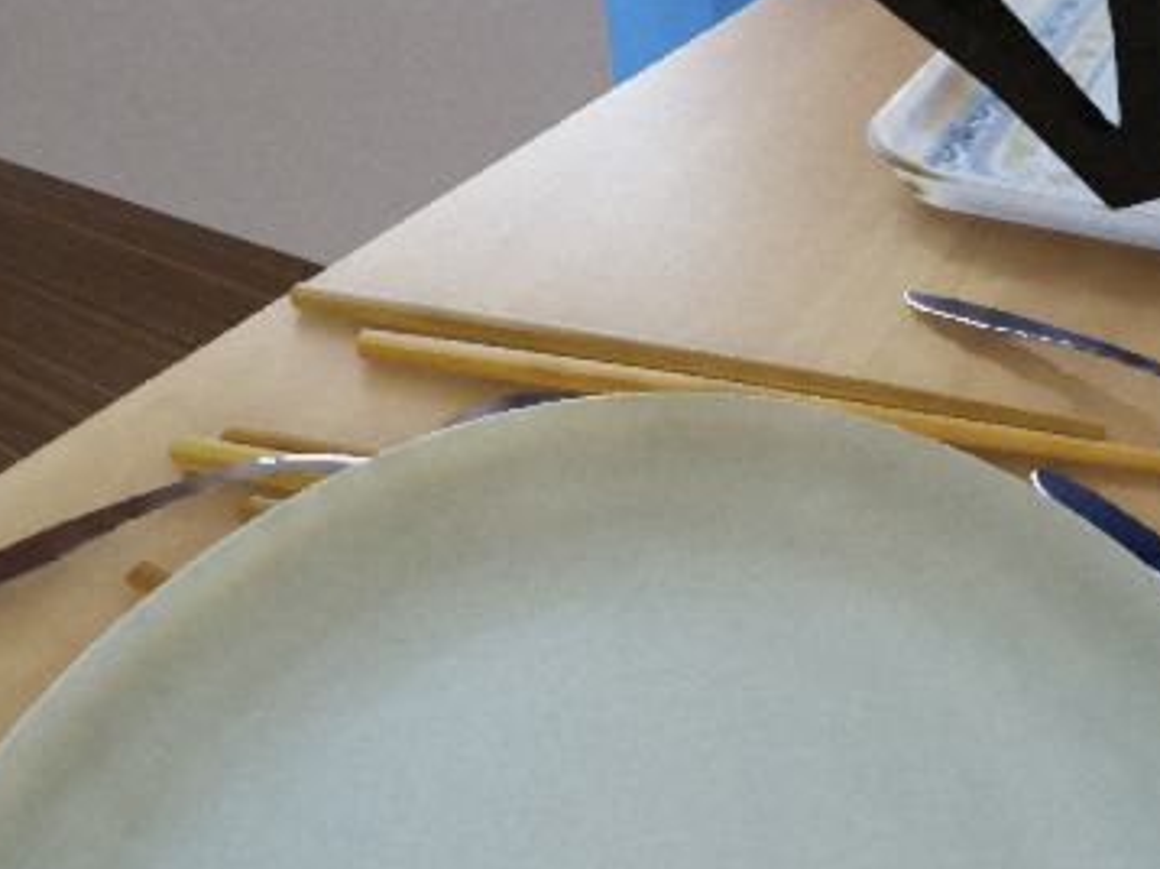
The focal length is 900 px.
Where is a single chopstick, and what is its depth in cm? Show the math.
Location: (487, 322)
Edges: (289, 293), (1107, 427)
Apparent size = √((1107 − 289)² + (427 − 293)²) = 829 px
Physical size ≈ 23.6 cm
Distance from the camera = focal length × physical size / apparent size = 900 × 23.6 / 829 = 25.6 cm
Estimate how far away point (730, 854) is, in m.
0.14
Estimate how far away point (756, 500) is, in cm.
17.8
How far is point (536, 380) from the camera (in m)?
0.24
